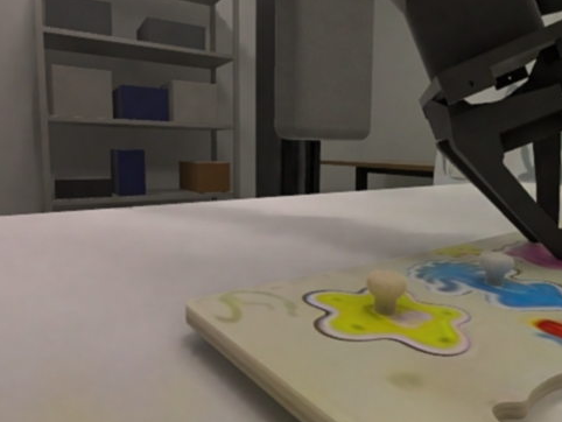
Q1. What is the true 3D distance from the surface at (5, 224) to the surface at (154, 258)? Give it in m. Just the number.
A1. 0.168

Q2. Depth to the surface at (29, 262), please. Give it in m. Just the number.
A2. 0.213

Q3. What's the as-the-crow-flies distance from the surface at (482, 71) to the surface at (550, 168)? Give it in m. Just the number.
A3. 0.096

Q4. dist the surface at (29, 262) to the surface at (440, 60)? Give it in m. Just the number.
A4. 0.225

